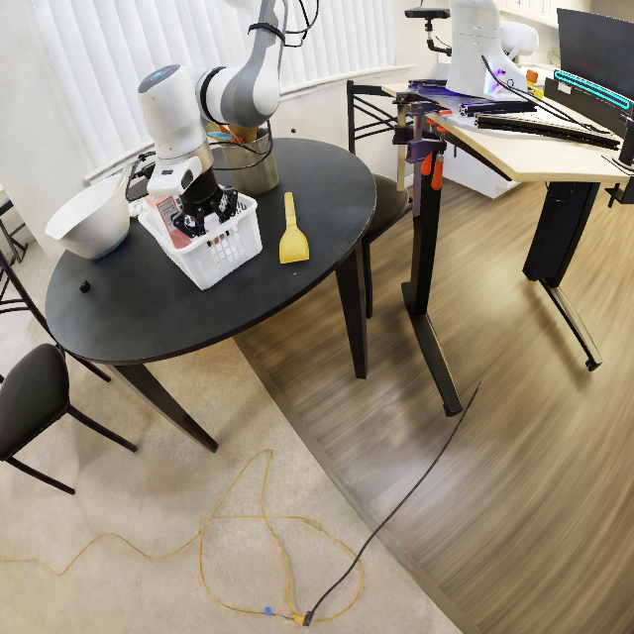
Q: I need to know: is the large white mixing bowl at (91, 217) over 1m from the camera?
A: No
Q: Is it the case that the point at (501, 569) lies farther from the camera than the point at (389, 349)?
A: No
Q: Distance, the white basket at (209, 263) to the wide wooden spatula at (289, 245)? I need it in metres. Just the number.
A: 0.173
